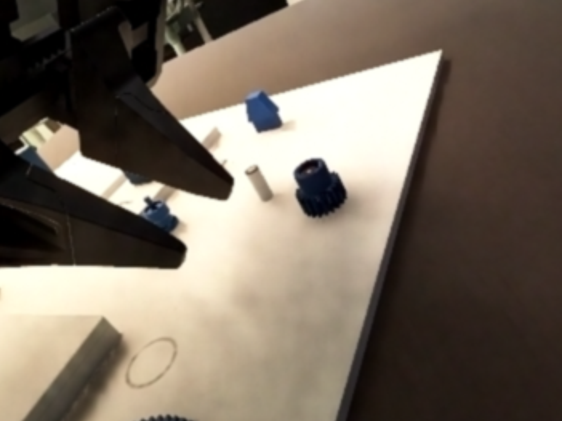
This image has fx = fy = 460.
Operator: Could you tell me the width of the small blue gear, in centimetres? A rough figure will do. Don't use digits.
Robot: two centimetres
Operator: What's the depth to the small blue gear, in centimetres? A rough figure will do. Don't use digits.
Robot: twenty-one centimetres
